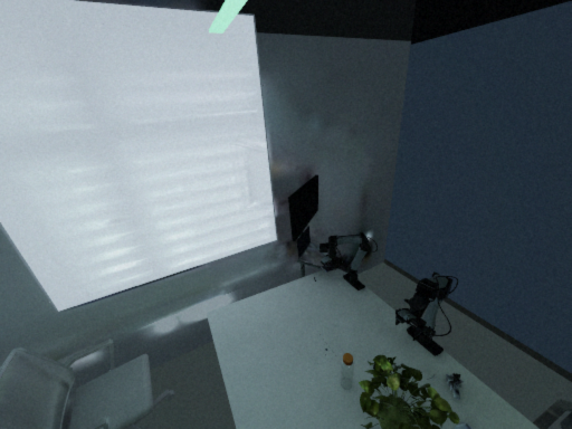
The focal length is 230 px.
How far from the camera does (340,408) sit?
1.155 meters

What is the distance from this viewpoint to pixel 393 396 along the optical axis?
1008 millimetres

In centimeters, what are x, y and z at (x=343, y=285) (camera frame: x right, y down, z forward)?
(47.5, 58.6, 192.8)

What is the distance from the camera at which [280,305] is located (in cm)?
178.2

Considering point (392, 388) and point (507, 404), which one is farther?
point (507, 404)

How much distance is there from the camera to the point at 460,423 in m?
1.054

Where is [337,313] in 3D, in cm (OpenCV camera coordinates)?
(37.3, 71.0, 167.7)

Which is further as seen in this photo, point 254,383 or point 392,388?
point 254,383

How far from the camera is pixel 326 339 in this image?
4.921ft

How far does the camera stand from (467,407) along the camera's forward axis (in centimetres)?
112.1

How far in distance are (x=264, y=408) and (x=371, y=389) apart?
54.8cm

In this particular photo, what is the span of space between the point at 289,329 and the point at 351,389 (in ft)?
1.642

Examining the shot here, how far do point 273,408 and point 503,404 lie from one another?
1.109m

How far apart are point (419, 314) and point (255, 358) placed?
0.965 metres

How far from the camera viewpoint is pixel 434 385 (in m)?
1.213

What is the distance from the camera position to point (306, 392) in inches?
48.37

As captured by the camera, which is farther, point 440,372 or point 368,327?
point 368,327
